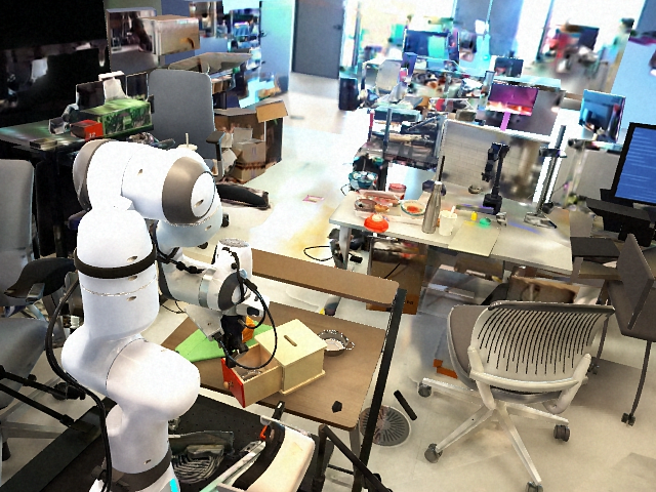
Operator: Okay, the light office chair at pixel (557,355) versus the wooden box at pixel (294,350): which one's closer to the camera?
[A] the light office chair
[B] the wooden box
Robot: B
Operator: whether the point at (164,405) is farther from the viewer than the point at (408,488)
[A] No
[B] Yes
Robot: A
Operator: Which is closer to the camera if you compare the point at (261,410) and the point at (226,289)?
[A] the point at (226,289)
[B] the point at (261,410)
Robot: A
